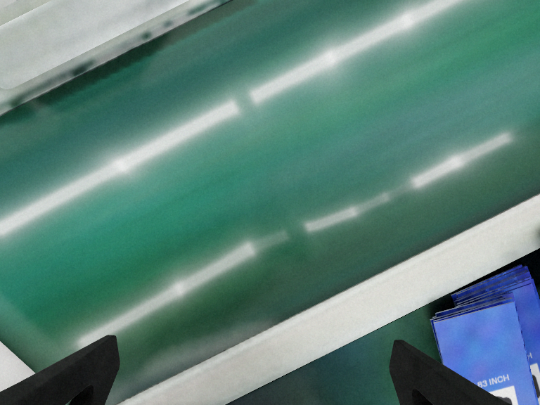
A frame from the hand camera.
Q: Next, the distance between the spot at pixel (361, 176) and the spot at pixel (119, 110).
A) 2in B) 4in C) 8in
A: C)
Q: depth of the spot at pixel (309, 364)
A) 26in B) 15in C) 9in D) 47in
A: C)
Q: How far from the camera would you say the spot at pixel (361, 176) is?
A) 5in B) 8in
A: B)
Q: Where along the depth axis is the spot at pixel (119, 110), counting from the camera?
A) 4in B) 8in C) 5in
A: B)
